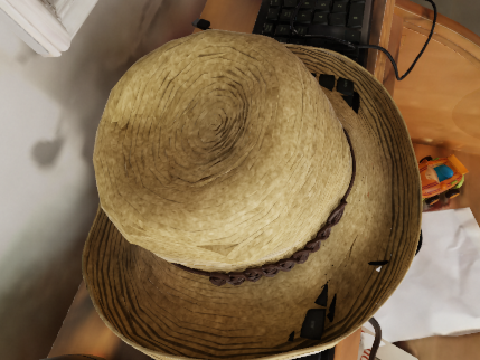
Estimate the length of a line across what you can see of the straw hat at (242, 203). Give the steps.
Actual span ≈ 24.2 cm
Endpoints: (97, 187), (421, 223)
Apparent span = √((421 − 97)² + (223 − 187)²) = 326 px
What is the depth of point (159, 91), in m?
0.229
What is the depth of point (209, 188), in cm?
18.1
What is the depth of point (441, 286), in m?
0.620
